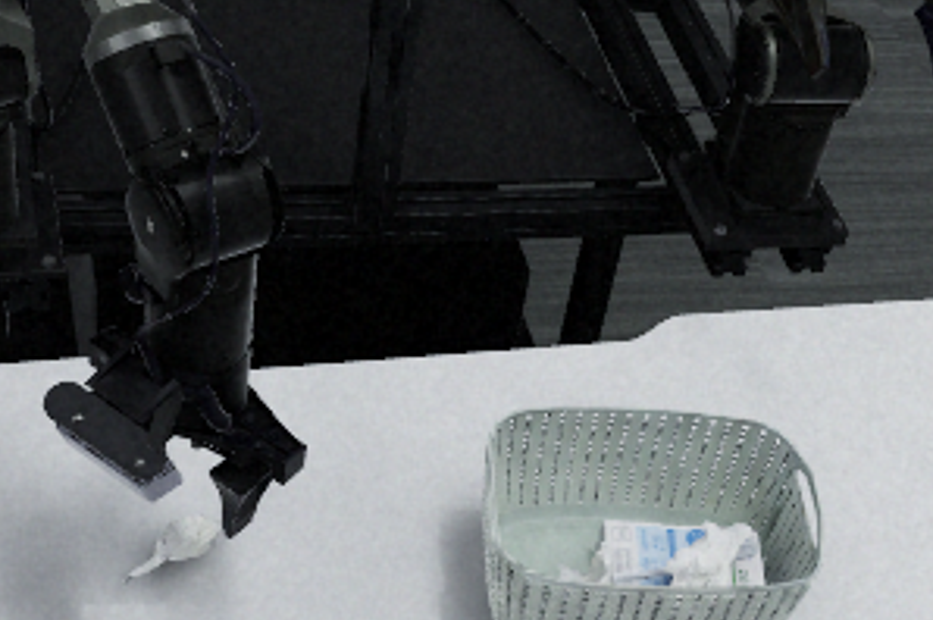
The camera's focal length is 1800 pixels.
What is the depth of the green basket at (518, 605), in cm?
118.0
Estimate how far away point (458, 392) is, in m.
1.294
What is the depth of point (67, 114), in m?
1.422
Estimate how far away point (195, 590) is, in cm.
111.8
